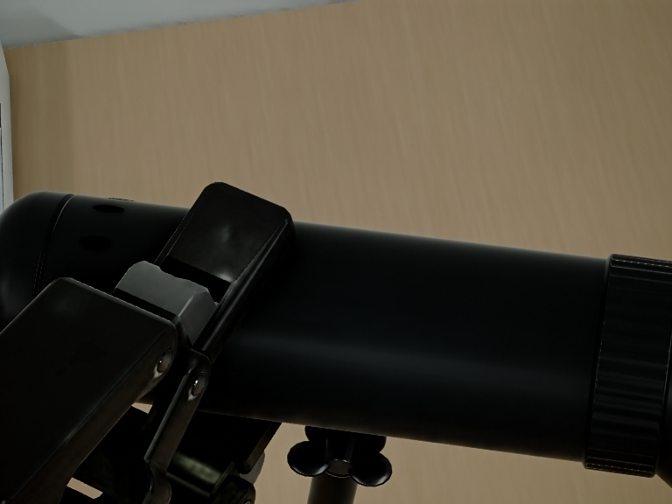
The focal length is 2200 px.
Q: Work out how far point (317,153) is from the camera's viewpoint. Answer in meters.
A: 1.4
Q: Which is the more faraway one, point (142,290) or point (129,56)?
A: point (129,56)
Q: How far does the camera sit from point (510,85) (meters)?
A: 1.5
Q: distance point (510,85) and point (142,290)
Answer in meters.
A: 1.0
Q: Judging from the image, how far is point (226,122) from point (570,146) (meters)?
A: 0.2
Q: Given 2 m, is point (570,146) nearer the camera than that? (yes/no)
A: yes
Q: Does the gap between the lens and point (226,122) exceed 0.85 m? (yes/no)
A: yes
